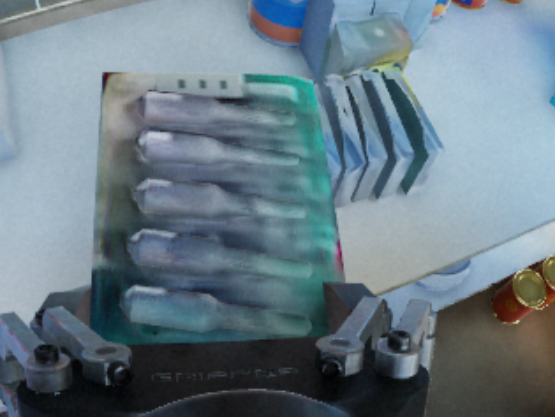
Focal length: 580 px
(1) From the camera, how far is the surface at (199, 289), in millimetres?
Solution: 206 millimetres
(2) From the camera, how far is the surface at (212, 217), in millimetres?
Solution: 219 millimetres
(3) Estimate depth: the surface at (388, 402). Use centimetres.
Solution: 11.5 centimetres
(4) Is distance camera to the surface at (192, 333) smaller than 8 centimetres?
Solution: No
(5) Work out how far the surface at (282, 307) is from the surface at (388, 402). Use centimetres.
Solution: 9.3 centimetres
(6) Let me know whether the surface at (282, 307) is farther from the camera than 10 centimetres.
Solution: Yes
